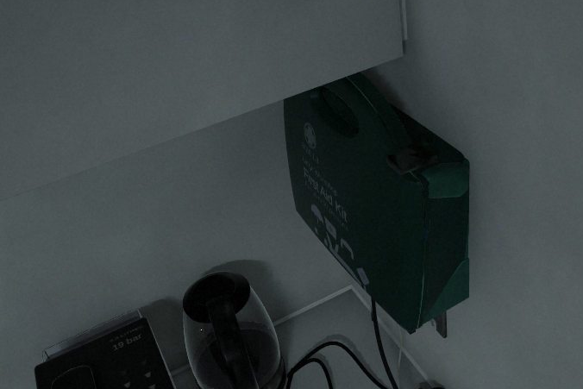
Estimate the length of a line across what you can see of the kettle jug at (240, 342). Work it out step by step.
Real size ≈ 15.1 cm
Edge pixels: (188, 360), (275, 331)
Size in the image = √((275 − 188)² + (360 − 331)²) = 92 px
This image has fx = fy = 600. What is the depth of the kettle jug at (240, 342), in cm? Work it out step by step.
Distance from the camera = focal length × real size ÷ size in the image = 600 × 15.1 ÷ 92 = 98.5 cm
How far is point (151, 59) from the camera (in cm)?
57.7
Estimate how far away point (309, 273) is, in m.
1.221
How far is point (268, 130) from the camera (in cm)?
102.6
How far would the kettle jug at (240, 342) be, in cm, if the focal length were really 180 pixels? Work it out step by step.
Distance from the camera = focal length × real size ÷ size in the image = 180 × 15.1 ÷ 92 = 29.5 cm
